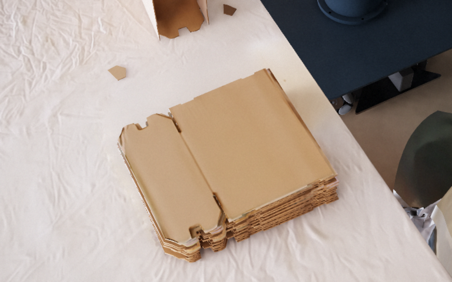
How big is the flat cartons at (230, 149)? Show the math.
Real span ≈ 28.5 cm
Edge pixels: (141, 190), (297, 119)
Apparent span = √((297 - 141)² + (190 - 119)²) = 171 px
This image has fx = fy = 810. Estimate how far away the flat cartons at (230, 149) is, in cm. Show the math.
Distance = focal length × real span / apparent span = 810 × 28.5 / 171 = 135.0 cm
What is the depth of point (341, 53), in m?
2.076
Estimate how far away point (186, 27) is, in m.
1.564
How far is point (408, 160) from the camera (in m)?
1.944
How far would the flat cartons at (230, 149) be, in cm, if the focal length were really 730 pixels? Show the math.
Distance = focal length × real span / apparent span = 730 × 28.5 / 171 = 121.7 cm
